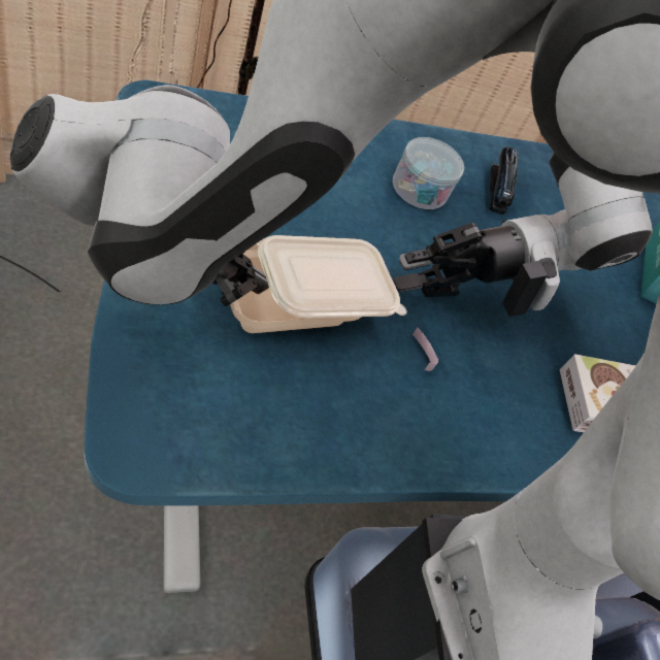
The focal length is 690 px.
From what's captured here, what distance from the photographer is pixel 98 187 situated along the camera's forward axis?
0.59 metres

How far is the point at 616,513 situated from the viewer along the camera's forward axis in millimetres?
487

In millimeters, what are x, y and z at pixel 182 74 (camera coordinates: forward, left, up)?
(1678, 359, 618)

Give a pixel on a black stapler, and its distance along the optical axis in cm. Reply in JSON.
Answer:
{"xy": [502, 174], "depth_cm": 116.6}

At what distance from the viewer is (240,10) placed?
61.63 inches

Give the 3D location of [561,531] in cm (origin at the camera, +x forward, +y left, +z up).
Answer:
(60.7, -20.3, -17.7)

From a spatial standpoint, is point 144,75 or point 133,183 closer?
point 133,183

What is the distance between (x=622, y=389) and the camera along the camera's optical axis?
1.931 ft

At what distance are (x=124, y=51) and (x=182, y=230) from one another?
51.46 inches

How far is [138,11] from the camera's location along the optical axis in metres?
1.53

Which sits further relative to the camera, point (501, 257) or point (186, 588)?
point (186, 588)

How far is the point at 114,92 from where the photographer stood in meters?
1.68

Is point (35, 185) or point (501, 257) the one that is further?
point (501, 257)

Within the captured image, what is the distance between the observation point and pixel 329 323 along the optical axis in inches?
36.07

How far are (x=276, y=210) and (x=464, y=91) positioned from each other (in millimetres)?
1492

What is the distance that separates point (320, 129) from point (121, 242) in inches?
7.35

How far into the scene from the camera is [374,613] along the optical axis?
0.96 m

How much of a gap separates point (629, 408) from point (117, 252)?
1.372 ft

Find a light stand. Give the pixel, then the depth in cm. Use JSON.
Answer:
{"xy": [250, 70], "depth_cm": 137.2}
